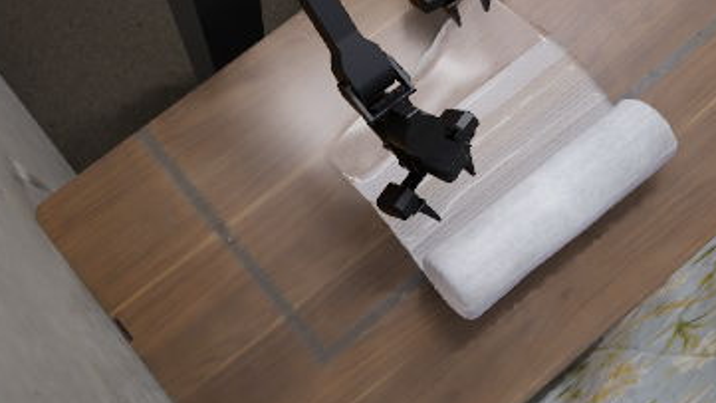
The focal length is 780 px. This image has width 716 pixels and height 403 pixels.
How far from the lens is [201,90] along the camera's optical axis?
129.2 cm

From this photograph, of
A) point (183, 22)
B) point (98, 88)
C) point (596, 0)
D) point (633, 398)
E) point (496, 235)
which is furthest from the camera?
point (98, 88)

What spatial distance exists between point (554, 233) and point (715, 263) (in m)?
0.233

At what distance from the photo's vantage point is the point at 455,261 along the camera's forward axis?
115.9 centimetres

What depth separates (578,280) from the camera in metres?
1.284

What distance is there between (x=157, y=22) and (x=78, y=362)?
151.6 cm

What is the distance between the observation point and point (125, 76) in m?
2.184

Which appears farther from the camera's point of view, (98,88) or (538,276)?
(98,88)

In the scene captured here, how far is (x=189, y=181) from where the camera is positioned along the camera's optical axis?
4.144ft

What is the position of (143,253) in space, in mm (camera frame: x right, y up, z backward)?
(-345, -83, -1237)

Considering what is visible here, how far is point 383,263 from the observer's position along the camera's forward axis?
4.147 ft

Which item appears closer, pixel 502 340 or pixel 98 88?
pixel 502 340

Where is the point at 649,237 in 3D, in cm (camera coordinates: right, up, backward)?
(48.1, -5.9, -130.6)

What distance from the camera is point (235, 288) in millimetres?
1238

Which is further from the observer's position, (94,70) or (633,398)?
(94,70)

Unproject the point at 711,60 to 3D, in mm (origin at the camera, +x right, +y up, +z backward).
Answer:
(609, 243, -1371)

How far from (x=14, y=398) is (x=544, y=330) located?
33.51 inches

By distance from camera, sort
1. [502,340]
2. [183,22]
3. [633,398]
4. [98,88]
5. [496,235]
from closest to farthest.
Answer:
1. [633,398]
2. [496,235]
3. [502,340]
4. [183,22]
5. [98,88]

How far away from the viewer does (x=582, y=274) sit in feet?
4.219

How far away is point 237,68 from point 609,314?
2.415ft

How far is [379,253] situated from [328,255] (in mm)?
84

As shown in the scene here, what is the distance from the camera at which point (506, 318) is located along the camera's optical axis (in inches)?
49.74

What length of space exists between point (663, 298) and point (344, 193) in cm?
51.5
